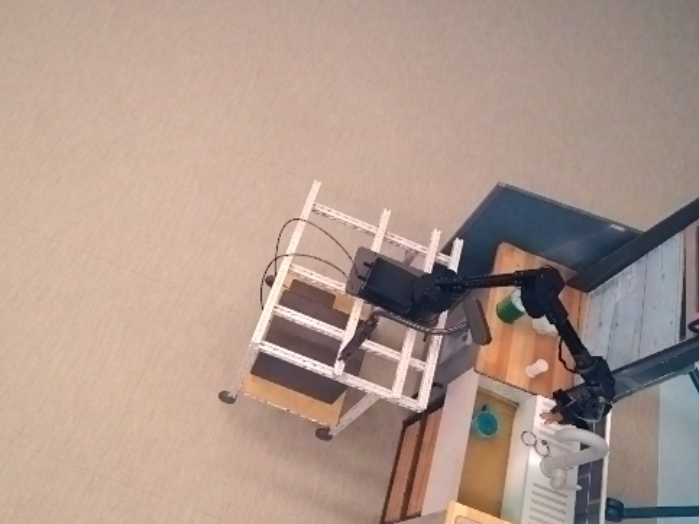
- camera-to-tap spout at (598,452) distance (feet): 4.1
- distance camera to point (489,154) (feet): 8.6
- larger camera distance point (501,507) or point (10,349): point (10,349)
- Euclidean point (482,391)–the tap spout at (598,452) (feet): 1.2
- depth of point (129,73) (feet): 7.5
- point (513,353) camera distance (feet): 5.1
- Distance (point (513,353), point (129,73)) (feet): 5.6
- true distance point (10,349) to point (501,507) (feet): 4.5
